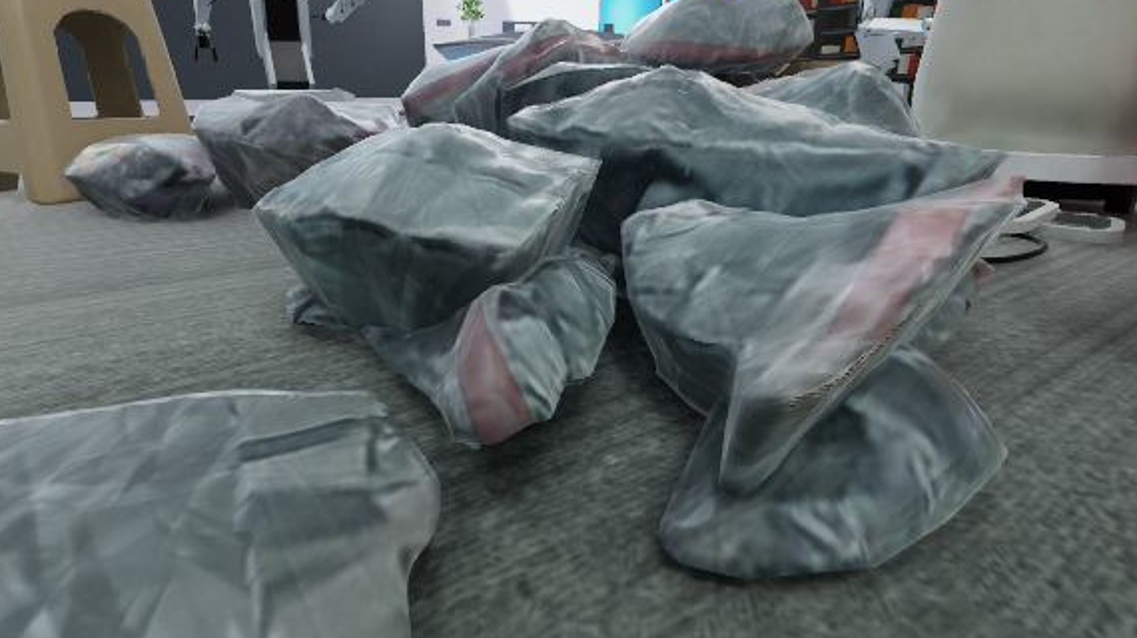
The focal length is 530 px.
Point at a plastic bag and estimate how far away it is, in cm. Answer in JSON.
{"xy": [918, 445], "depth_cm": 22.0}
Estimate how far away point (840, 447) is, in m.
0.23
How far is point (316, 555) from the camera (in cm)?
19.7
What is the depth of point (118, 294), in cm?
55.8
